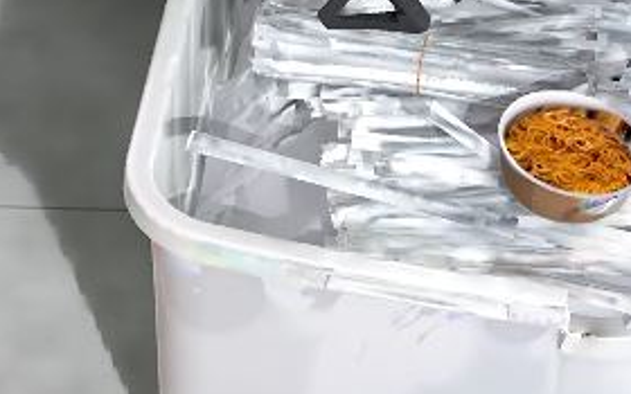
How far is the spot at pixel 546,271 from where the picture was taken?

8.9 feet.

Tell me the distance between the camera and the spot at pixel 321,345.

9.2 feet.

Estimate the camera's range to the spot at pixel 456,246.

8.9 feet.

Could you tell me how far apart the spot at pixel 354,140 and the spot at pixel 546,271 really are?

0.7 feet.

